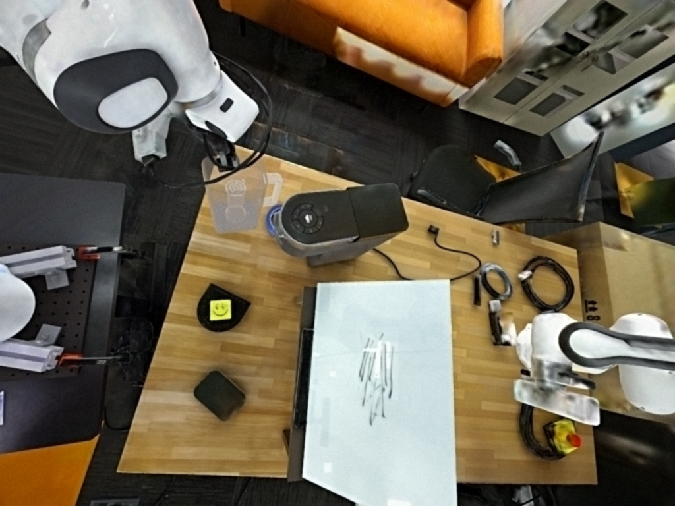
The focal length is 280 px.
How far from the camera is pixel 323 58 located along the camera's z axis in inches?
78.92

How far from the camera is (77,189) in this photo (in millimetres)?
714

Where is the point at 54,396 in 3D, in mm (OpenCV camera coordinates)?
(-632, 320, 618)

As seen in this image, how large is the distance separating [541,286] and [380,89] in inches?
69.03

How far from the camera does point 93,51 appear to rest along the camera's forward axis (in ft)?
0.82

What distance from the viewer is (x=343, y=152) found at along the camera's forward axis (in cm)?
187.9

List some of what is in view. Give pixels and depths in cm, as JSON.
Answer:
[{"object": "yellow emergency stop button", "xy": [561, 441], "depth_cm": 95.1}, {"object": "coffee machine", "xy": [376, 218], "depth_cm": 62.5}, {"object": "chair", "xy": [465, 182], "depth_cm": 150.9}, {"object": "dark stand", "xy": [308, 304], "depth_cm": 65.0}, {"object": "whiteboard", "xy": [378, 418], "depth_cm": 50.7}]

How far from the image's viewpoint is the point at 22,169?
131.8cm

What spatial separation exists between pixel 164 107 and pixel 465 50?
7.086ft

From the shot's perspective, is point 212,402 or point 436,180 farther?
point 436,180

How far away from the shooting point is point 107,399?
1227mm

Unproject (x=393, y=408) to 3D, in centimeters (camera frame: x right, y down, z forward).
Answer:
(10.1, 27.9, 49.6)

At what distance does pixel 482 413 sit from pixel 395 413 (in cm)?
65.3

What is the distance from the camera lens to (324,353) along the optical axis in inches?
23.67

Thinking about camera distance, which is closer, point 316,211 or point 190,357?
point 316,211

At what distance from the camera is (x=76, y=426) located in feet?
2.03

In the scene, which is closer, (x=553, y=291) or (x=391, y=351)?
(x=391, y=351)

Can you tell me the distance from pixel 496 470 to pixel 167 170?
1.96 metres
